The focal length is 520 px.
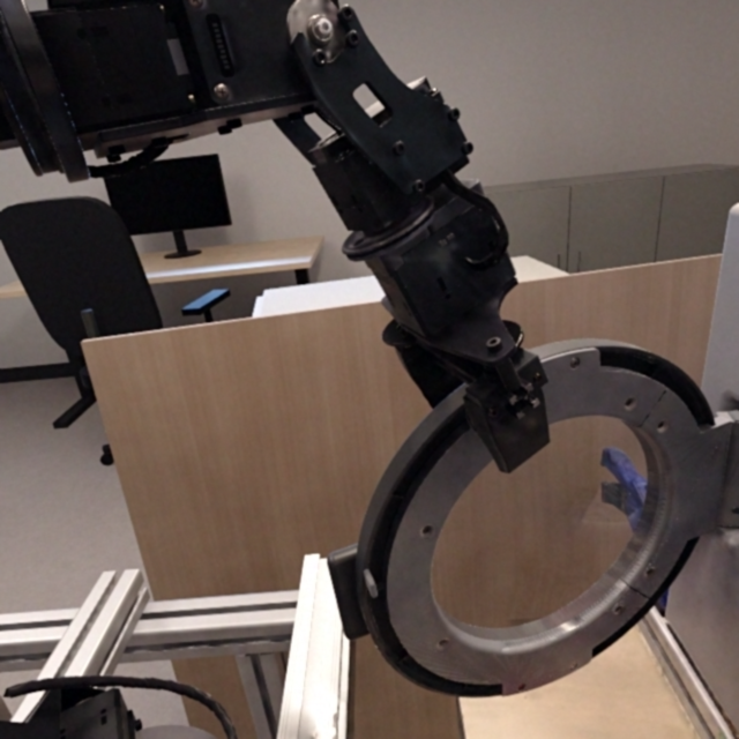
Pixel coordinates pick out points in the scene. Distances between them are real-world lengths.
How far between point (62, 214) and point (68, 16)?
1.78 m

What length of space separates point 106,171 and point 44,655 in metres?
0.51

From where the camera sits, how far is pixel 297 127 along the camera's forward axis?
191 millimetres

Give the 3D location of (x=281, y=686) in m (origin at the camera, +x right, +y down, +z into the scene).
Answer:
(-0.084, 0.300, 0.496)

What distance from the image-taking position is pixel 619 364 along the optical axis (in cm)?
27.2

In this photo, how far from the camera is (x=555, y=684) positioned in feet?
1.43

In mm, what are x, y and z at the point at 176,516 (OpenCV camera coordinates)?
(-299, 228, 810)

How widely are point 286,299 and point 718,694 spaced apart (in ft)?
3.03

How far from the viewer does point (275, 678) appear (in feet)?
1.61

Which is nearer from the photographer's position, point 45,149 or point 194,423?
point 45,149

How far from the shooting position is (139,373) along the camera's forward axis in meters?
0.74

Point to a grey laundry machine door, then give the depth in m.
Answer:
(554, 591), 0.317 m

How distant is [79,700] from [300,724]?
168 mm

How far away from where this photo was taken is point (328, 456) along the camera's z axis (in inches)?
32.05

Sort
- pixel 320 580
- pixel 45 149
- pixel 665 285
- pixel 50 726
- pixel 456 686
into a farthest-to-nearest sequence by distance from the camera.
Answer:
pixel 665 285, pixel 320 580, pixel 456 686, pixel 50 726, pixel 45 149

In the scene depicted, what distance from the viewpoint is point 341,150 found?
17.3cm

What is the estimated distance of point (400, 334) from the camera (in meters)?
0.24

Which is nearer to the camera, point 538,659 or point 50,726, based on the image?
point 50,726
